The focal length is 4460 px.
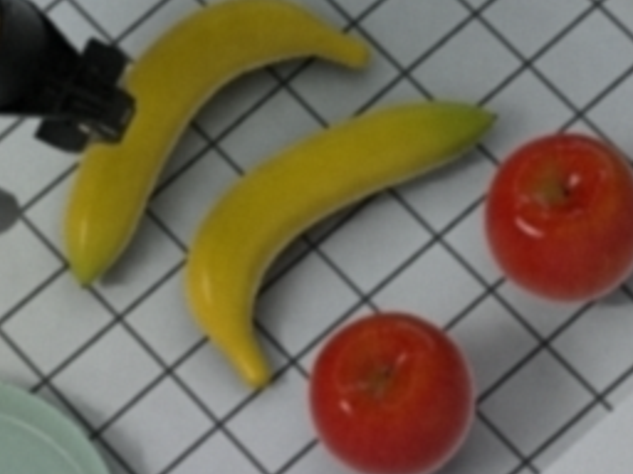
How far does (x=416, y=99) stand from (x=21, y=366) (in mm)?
242

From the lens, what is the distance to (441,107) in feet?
7.30

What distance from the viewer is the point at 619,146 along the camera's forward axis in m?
2.24

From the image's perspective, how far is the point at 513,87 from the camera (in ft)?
7.41

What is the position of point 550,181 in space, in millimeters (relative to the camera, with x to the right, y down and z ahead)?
(113, -27, 2160)

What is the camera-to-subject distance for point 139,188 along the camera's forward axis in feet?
7.33

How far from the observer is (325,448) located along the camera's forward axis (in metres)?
2.15

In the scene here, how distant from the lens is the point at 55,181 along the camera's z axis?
2.27 meters

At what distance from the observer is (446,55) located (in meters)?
2.27

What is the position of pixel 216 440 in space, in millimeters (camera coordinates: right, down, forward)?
(-49, 101, 2206)

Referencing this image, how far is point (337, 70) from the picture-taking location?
2.27m

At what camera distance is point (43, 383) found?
7.317 ft

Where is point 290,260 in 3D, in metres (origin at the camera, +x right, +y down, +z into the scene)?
(-0.013, 0.012, 2.238)
